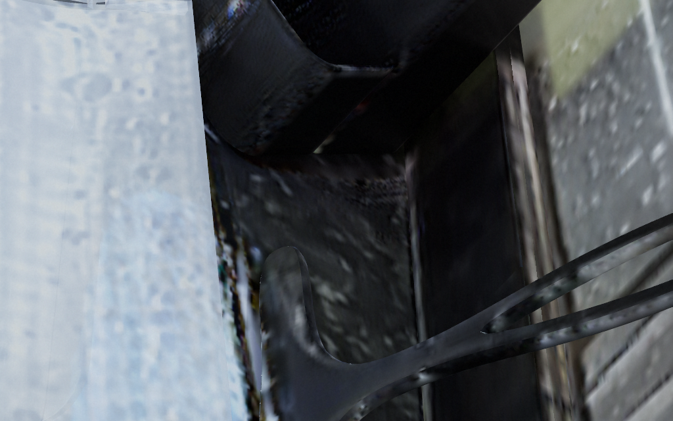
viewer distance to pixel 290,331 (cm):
67.3
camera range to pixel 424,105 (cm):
78.5
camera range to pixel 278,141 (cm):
74.8
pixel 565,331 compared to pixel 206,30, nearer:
pixel 565,331
